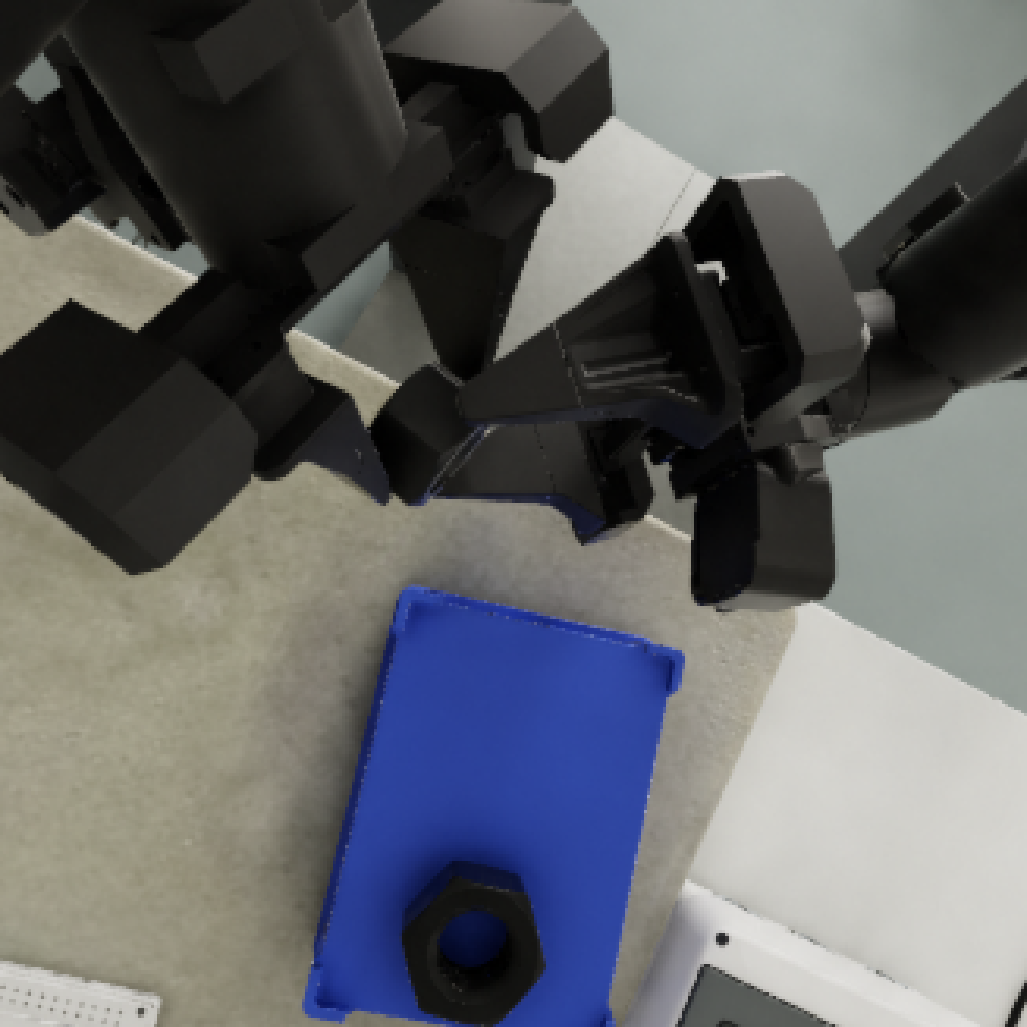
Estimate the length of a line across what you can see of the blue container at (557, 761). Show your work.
Actual size ~ 14.7 cm
Opposite edges: (348, 798), (636, 856)
Size in the image = sqrt((636 - 348)**2 + (856 - 798)**2) = 294 px
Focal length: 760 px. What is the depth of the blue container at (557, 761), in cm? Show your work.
Depth = focal length * actual size / size in the image = 760 * 14.7 / 294 = 38.0 cm
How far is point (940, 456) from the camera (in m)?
1.27
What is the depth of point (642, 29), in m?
1.28
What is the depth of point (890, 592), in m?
1.23
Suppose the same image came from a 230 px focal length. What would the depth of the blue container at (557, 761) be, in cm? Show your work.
Depth = focal length * actual size / size in the image = 230 * 14.7 / 294 = 11.5 cm
